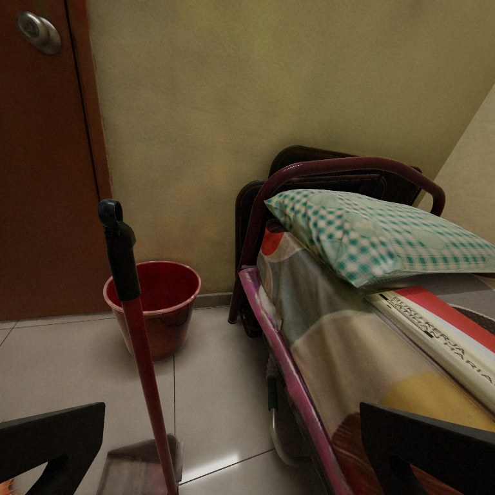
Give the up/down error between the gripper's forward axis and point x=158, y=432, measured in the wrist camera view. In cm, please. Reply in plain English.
Approximately 20.0 cm down.

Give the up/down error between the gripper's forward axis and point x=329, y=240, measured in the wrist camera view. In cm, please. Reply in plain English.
Approximately 12.8 cm up.

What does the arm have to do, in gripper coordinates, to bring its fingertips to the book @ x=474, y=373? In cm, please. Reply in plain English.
The hand-frame displacement from the fingertips to the book @ x=474, y=373 is 33.5 cm to the right, 9.1 cm down and 24.4 cm forward.

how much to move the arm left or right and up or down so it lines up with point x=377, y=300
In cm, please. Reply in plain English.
Slide 26.1 cm to the right and 0.1 cm up.

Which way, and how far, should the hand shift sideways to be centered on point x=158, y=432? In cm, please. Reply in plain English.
Something like 13.9 cm to the left.

